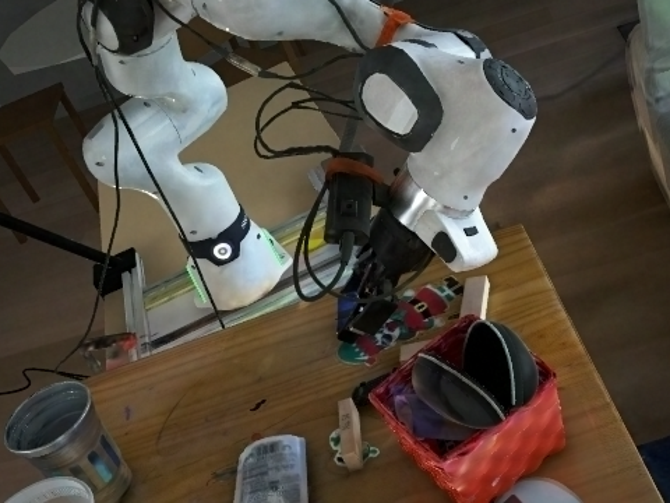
sensor-to-black container at (455, 393) distance (centimetres): 72.2
farther item, point (566, 488) vs point (102, 432): point (102, 432)
depth diff point (205, 175) - the wooden block at (355, 439) (centimetres): 56.7
farther one between point (247, 372) and the metal can at (71, 440): point (247, 372)
nearest pick (point (561, 484), point (246, 228)): point (561, 484)
point (370, 284) depth estimate (centimetres): 99.7
distance the metal can at (71, 440) to the wooden block at (355, 439) (centimetres): 28.1
